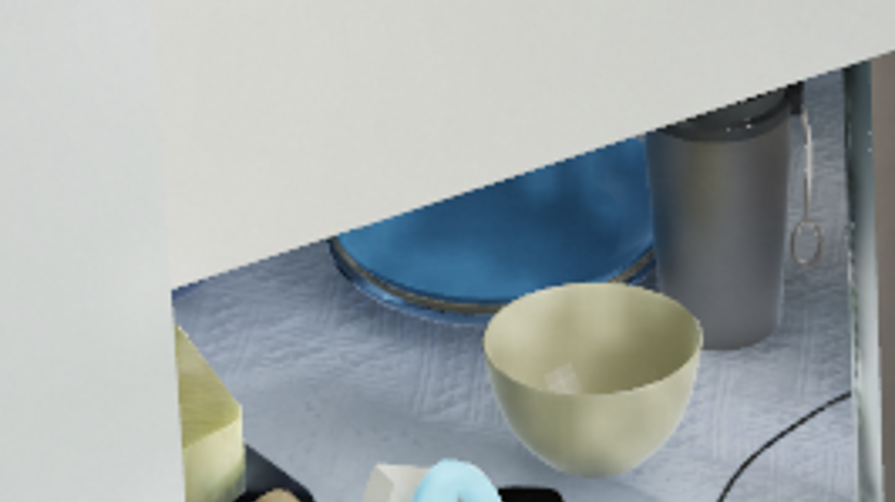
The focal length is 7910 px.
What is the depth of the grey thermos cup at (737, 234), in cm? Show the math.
Real size ~ 7.4 cm
Opposite edges: (653, 241), (786, 230)
Size in pixels = sqrt((786 - 653)**2 + (241 - 230)**2) = 133 px
Depth = focal length * real size / size in pixels = 7910 * 7.4 / 133 = 440.1 cm
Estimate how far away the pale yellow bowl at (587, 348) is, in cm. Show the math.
Real size ~ 11.2 cm
Opposite edges: (488, 380), (696, 380)
Size in pixels = 696 - 488 = 208 px
Depth = focal length * real size / size in pixels = 7910 * 11.2 / 208 = 425.9 cm
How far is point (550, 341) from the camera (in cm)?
433.6
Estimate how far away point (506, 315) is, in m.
4.310
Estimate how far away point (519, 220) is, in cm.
448.6
